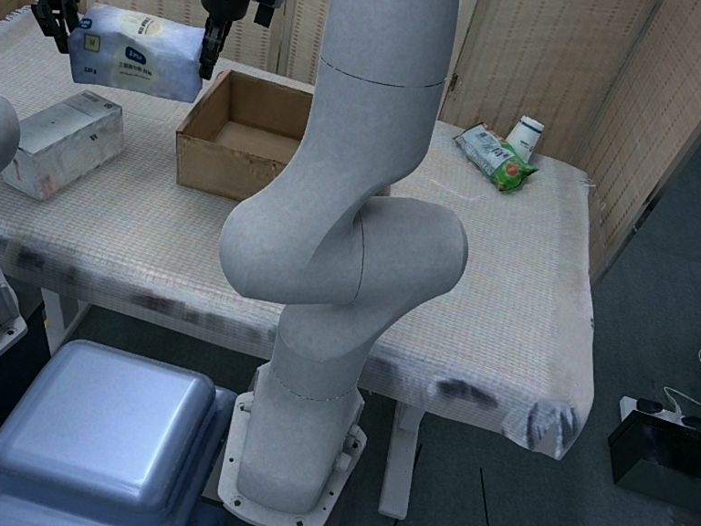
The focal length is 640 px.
Distance (the white box @ (43,169), the white paper cup @ (525,144)) (metres) = 0.98
nearest pick (the white paper cup @ (525,144), the black case @ (655,473)) = white paper cup
camera-to-pixel (629,2) distance (metres) = 1.53
further back: the white box @ (43,169) or the snack bag @ (477,145) = snack bag
sensor-to-pixel (279,200) distance (metres) = 0.58
camera depth of pixel (297,7) (metres) = 1.67
farther from lens, pixel (604,241) or pixel (511,257) = pixel (604,241)
